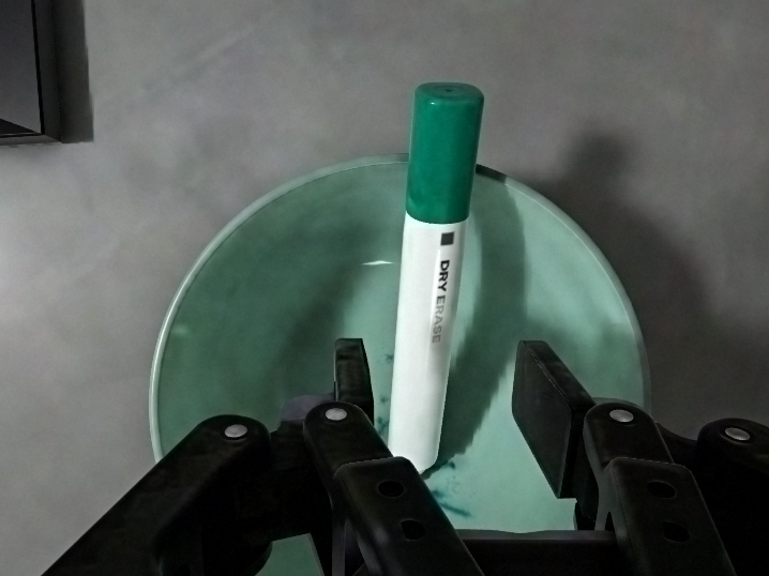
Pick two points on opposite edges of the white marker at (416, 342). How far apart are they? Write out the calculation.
Actual size ≈ 1.8 cm
Edges: (395, 340), (451, 347)
Apparent size = √((451 − 395)² + (347 − 340)²) = 56 px
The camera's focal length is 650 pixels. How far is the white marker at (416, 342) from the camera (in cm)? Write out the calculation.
Distance from the camera = focal length × actual size ÷ apparent size = 650 × 1.8 ÷ 56 = 20.9 cm
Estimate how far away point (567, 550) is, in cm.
9.2
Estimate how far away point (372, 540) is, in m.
0.08
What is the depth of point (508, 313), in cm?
24.9
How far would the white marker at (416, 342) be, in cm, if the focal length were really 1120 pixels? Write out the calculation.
Distance from the camera = focal length × actual size ÷ apparent size = 1120 × 1.8 ÷ 56 = 36.0 cm
